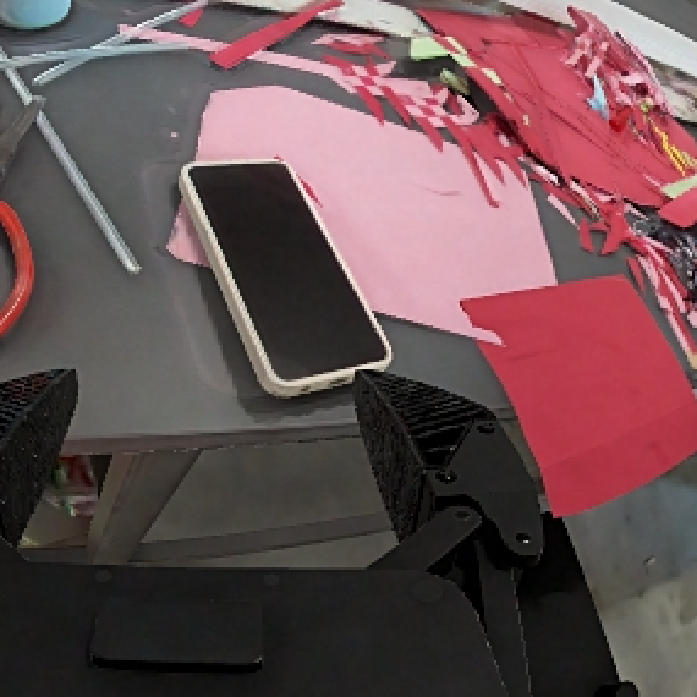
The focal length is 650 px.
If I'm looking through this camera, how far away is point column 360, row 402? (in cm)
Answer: 19.5 cm
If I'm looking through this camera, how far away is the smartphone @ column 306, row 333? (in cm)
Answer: 35.2 cm
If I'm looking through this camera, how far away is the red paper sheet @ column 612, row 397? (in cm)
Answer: 46.3 cm
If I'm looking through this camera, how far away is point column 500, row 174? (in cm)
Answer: 55.4 cm
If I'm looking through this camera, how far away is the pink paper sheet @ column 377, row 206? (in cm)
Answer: 46.2 cm
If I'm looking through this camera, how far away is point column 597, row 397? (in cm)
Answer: 45.3 cm
